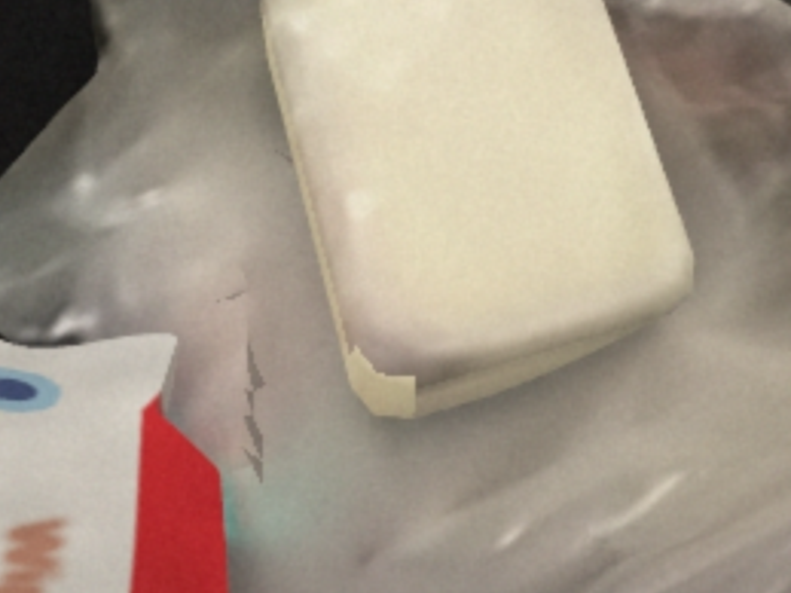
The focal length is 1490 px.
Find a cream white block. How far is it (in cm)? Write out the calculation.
Pixel: (526, 111)
Endpoints: (302, 197), (641, 110)
Apparent size = √((641 − 302)² + (197 − 110)²) = 350 px
Physical size ≈ 8.2 cm
Distance = focal length × physical size / apparent size = 1490 × 8.2 / 350 = 34.9 cm
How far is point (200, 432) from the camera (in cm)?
35.1
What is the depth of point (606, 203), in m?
0.341
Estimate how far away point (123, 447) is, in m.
0.330
